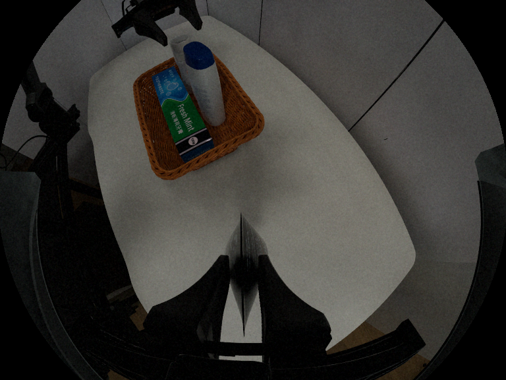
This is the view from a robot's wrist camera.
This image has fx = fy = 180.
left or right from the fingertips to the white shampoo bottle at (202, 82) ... left
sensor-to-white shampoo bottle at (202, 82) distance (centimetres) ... 21.5
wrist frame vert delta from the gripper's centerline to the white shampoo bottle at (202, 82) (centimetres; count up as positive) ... 17.5
